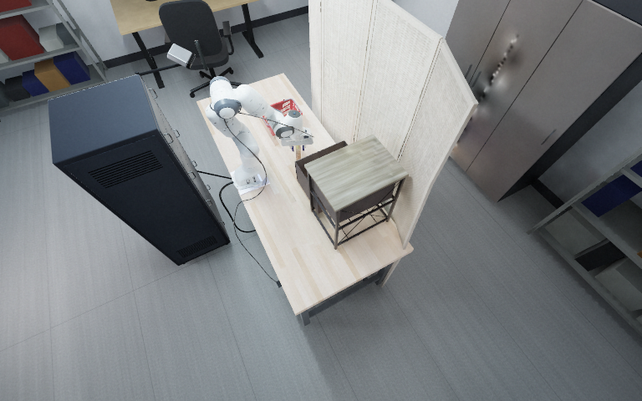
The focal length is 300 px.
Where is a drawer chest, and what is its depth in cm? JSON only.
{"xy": [333, 173], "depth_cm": 143.4}
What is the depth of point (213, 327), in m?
2.24
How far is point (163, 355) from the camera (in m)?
2.15
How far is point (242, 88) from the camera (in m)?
1.40
